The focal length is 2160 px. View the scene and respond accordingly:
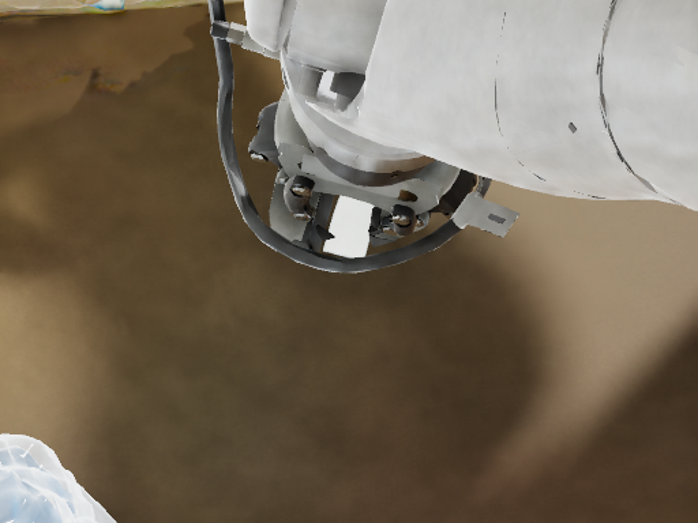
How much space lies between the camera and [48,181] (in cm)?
107.1

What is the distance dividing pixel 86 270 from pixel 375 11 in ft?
1.195

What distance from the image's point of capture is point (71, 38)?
111.9 cm

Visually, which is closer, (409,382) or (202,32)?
(409,382)

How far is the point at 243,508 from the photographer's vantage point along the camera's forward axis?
97.4cm

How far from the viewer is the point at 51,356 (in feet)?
3.339

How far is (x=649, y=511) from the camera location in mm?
970

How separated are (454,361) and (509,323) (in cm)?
3.3

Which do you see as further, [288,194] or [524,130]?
[288,194]

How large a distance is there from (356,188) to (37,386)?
0.669 ft

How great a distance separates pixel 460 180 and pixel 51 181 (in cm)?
25.3

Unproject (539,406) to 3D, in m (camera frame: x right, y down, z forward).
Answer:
(0.088, 0.067, 0.999)

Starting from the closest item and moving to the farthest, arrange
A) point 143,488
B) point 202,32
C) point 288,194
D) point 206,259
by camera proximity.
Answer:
point 288,194, point 143,488, point 206,259, point 202,32

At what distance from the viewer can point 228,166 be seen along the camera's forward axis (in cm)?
86.1

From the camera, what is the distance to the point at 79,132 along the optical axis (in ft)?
3.567

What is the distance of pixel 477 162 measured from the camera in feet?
2.081

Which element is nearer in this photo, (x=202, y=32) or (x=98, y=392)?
(x=98, y=392)

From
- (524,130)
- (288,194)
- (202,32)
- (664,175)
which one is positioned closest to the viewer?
(664,175)

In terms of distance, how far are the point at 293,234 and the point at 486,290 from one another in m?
0.126

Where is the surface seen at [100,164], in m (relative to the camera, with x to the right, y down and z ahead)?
(-0.124, -0.049, 1.077)

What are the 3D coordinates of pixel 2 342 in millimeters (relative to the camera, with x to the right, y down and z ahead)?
(-164, 38, 1022)

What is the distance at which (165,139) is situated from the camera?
3.556 ft

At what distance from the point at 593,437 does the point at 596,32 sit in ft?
1.482
